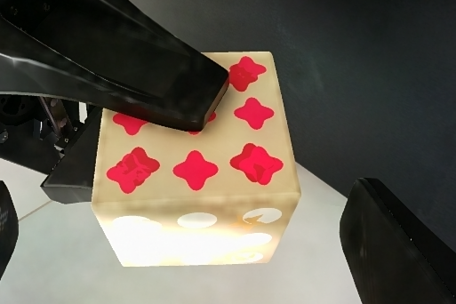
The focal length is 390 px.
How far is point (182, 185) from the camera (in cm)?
10.4
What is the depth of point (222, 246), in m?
0.128
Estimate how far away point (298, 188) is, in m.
0.103
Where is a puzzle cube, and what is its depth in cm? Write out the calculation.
Location: (185, 196)
Edge pixels: (96, 161), (294, 156)
Span in pixels = sqrt((294 - 96)**2 + (161 - 156)**2) = 198 px
Physical span ~ 5.5 cm
Depth = focal length * physical span / span in pixels = 390 * 5.5 / 198 = 10.8 cm
